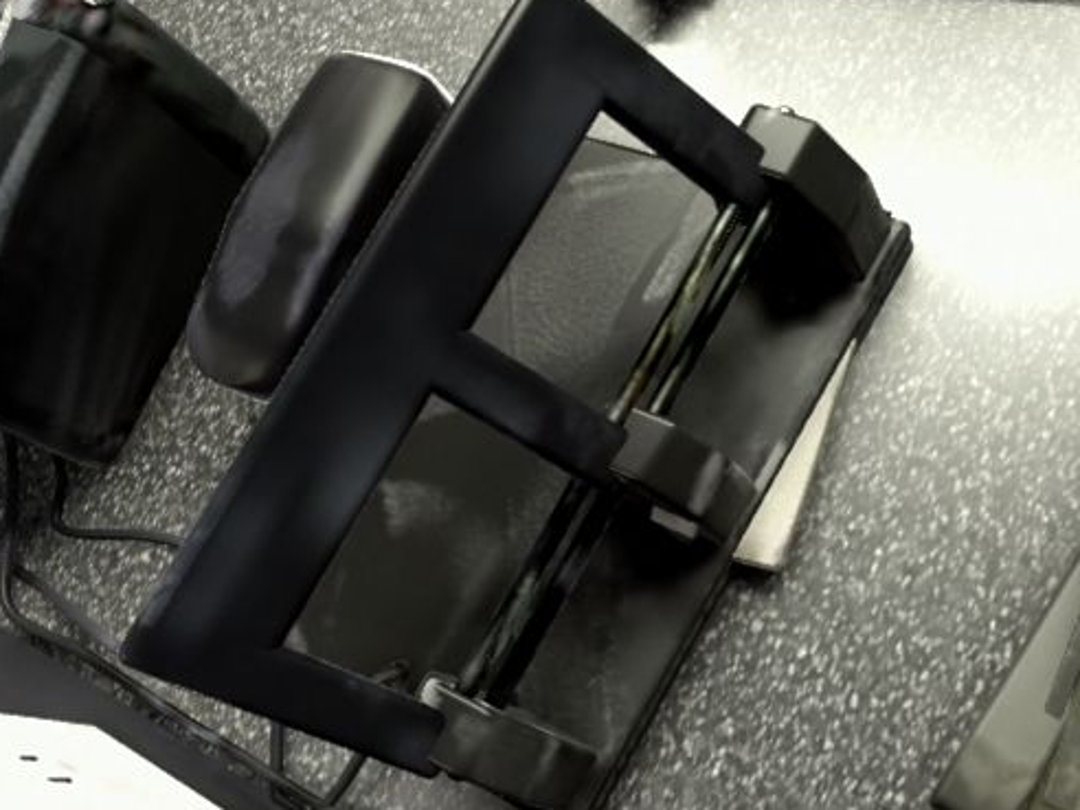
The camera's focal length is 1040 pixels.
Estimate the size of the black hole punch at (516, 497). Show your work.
Real span: about 23.8 cm
Edges: (359, 754), (758, 103)
Span in pixels = sqrt((758 - 359)^2 + (754 - 103)^2) = 764 px
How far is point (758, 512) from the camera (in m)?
0.358
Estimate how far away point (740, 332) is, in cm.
37.3
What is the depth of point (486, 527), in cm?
38.4
